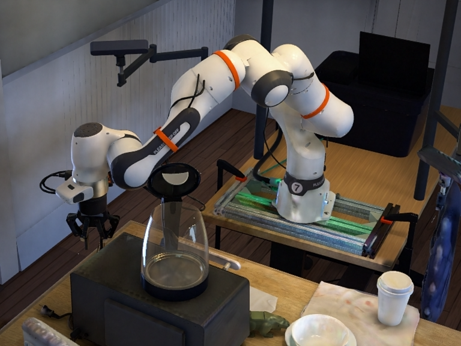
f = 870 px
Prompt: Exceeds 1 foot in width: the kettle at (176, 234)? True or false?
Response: false

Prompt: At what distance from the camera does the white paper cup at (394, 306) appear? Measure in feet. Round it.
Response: 7

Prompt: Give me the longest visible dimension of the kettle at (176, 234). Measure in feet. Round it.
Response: 1

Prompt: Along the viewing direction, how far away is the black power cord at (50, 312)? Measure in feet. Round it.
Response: 7

